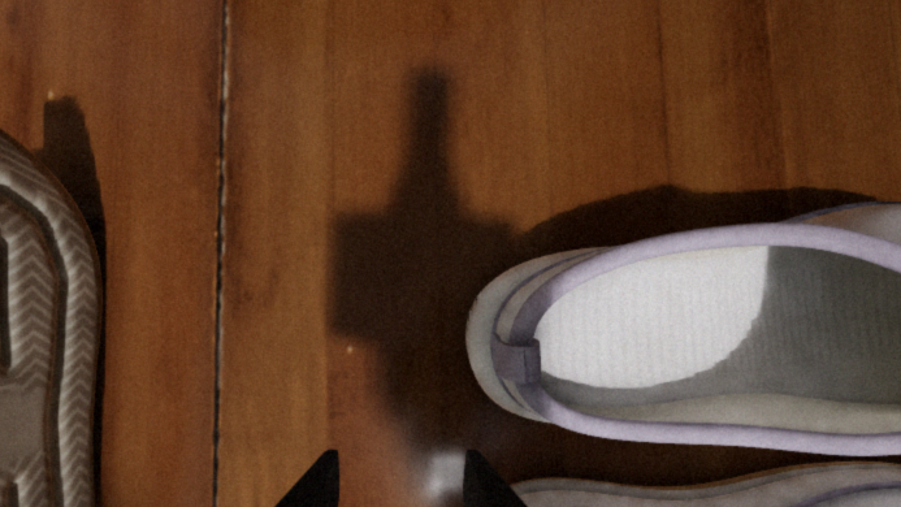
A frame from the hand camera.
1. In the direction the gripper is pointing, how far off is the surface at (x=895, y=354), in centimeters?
8.1
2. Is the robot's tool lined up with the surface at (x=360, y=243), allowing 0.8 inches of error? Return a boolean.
False
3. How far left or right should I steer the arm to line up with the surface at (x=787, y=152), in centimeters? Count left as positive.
-22.3
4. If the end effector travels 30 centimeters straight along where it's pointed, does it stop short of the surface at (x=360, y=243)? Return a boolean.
False
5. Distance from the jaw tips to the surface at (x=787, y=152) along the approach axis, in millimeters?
154
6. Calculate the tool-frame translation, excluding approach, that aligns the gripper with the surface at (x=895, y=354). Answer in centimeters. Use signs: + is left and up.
-23.8, -1.9
